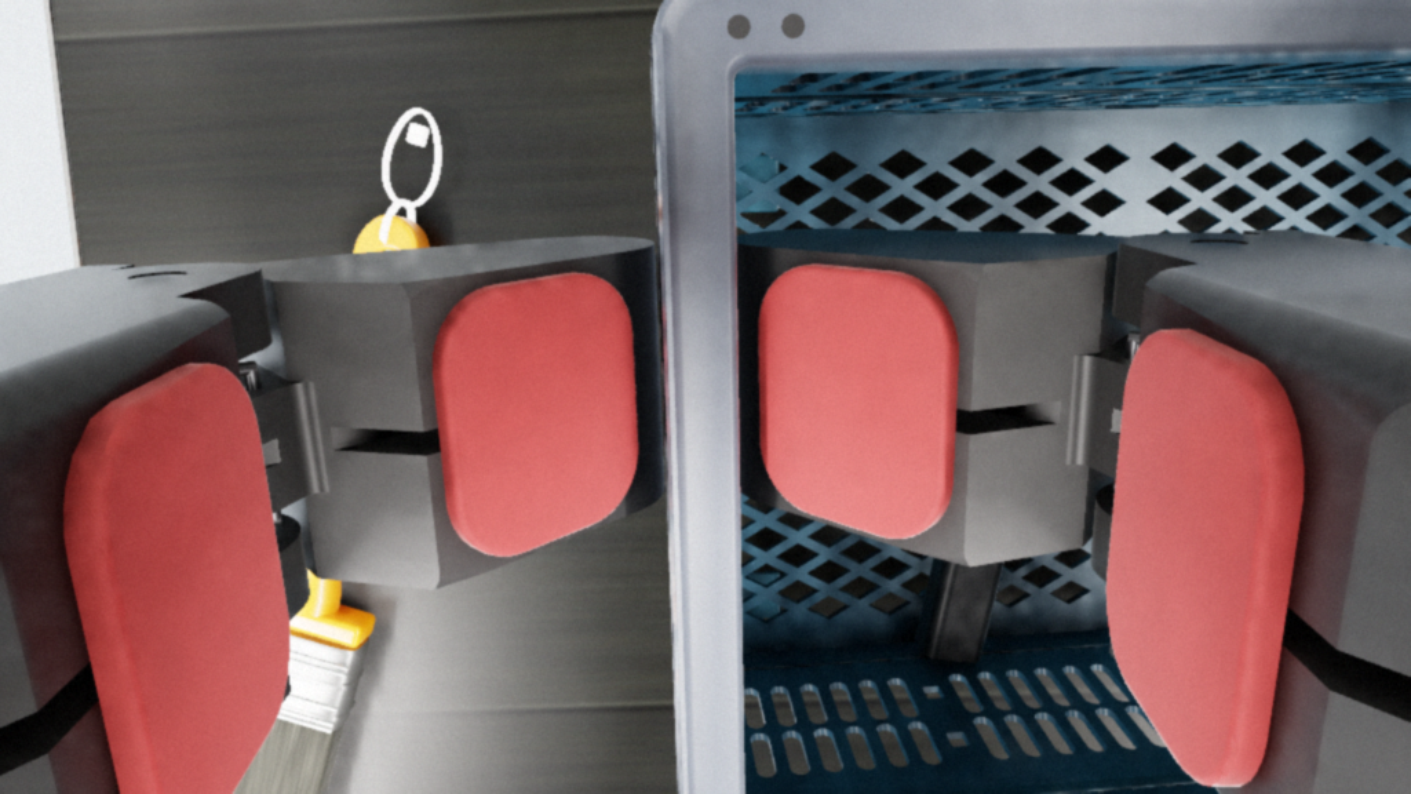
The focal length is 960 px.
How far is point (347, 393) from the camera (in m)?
0.113
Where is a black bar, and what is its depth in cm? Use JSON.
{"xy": [959, 614], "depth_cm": 29.5}
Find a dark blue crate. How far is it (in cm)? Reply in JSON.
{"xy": [922, 62], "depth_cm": 12.1}
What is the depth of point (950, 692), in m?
0.287
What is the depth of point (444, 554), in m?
0.117
